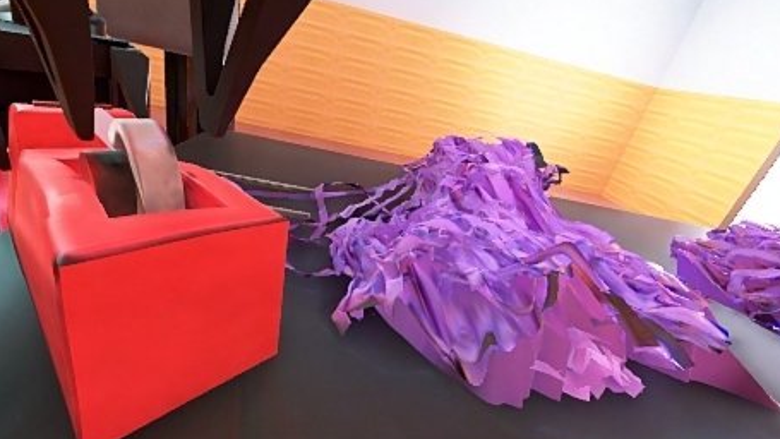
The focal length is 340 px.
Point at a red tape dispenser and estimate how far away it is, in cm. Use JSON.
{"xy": [119, 357], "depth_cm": 9.0}
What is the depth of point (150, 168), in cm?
11.0
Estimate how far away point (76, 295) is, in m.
0.076
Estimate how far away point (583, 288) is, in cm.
15.5
